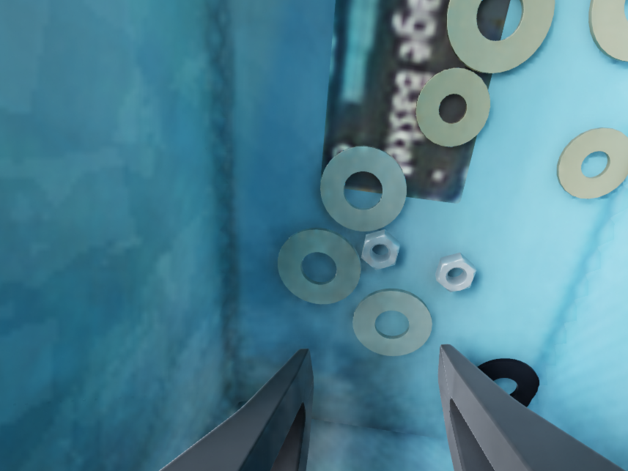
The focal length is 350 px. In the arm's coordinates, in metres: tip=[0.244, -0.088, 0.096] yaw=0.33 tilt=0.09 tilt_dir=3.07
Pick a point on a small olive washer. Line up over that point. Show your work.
Small olive washer: pixel (478, 105)
Spot straight below the gripper: (376, 337)
Error right in the image ≈ 0.026 m
Error up in the image ≈ 0.070 m
Image right, in the arm's axes = (cos(yaw), sin(yaw)) = (cos(0.33), sin(0.33)) = (0.946, 0.324)
Image up, in the arm's axes = (-sin(yaw), cos(yaw)) = (-0.324, 0.946)
Move = error right * image right + error up * image up = 0.026 * (0.946, 0.324) + 0.070 * (-0.324, 0.946) = (0.002, 0.075) m
Goal = tip + move = (0.244, -0.088) + (0.002, 0.075) = (0.246, -0.013) m
Length of the move = sqrt(0.002^2 + 0.075^2) = 0.075 m
Already lined up (within 0.02 m)? 0.075 >= 0.02, so no
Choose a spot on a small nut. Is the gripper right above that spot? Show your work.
Small nut: pixel (446, 261)
Spot straight below the gripper: (376, 337)
Error right in the image ≈ 0.021 m
Error up in the image ≈ 0.030 m
Image right, in the arm's axes = (cos(yaw), sin(yaw)) = (cos(0.33), sin(0.33)) = (0.946, 0.324)
Image up, in the arm's axes = (-sin(yaw), cos(yaw)) = (-0.324, 0.946)
Move = error right * image right + error up * image up = 0.021 * (0.946, 0.324) + 0.030 * (-0.324, 0.946) = (0.010, 0.035) m
Goal = tip + move = (0.244, -0.088) + (0.010, 0.035) = (0.254, -0.053) m
Length of the move = sqrt(0.010^2 + 0.035^2) = 0.036 m
Lined up (within 0.02 m)? 0.036 >= 0.02, so no
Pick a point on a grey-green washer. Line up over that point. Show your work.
Grey-green washer: pixel (376, 219)
Spot straight below the gripper: (376, 337)
Error right in the image ≈ 0.002 m
Error up in the image ≈ 0.042 m
Image right, in the arm's axes = (cos(yaw), sin(yaw)) = (cos(0.33), sin(0.33)) = (0.946, 0.324)
Image up, in the arm's axes = (-sin(yaw), cos(yaw)) = (-0.324, 0.946)
Move = error right * image right + error up * image up = 0.002 * (0.946, 0.324) + 0.042 * (-0.324, 0.946) = (-0.012, 0.040) m
Goal = tip + move = (0.244, -0.088) + (-0.012, 0.040) = (0.232, -0.048) m
Length of the move = sqrt((-0.012)^2 + 0.040^2) = 0.042 m
Already lined up (within 0.02 m)? 0.042 >= 0.02, so no
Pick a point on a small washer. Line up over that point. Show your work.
Small washer: pixel (569, 158)
Spot straight below the gripper: (376, 337)
Error right in the image ≈ 0.050 m
Error up in the image ≈ 0.057 m
Image right, in the arm's axes = (cos(yaw), sin(yaw)) = (cos(0.33), sin(0.33)) = (0.946, 0.324)
Image up, in the arm's axes = (-sin(yaw), cos(yaw)) = (-0.324, 0.946)
Move = error right * image right + error up * image up = 0.050 * (0.946, 0.324) + 0.057 * (-0.324, 0.946) = (0.029, 0.070) m
Goal = tip + move = (0.244, -0.088) + (0.029, 0.070) = (0.273, -0.018) m
Length of the move = sqrt(0.029^2 + 0.070^2) = 0.076 m
Already lined up (within 0.02 m)? 0.076 >= 0.02, so no
